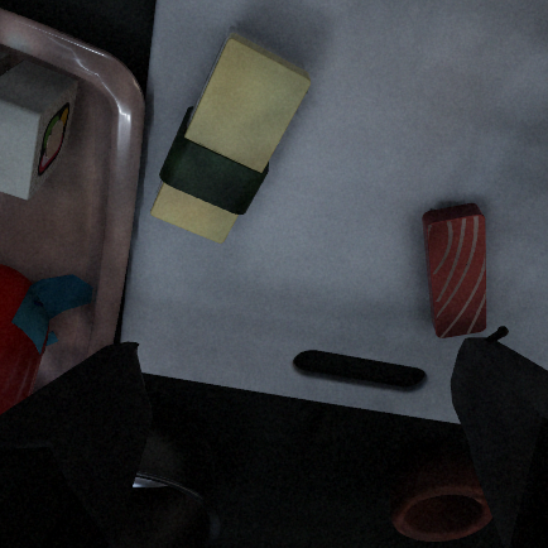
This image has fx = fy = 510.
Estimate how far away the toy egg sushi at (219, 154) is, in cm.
19.2
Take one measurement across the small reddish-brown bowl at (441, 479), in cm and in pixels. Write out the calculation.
Actual size ≈ 6.8 cm
Edge pixels: (417, 449), (449, 540)
Size in pixels = √((449 − 417)² + (540 − 449)²) = 96 px
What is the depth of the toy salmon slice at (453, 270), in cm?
24.6
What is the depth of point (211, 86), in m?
0.173
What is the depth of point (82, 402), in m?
0.073
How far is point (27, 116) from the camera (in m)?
0.174
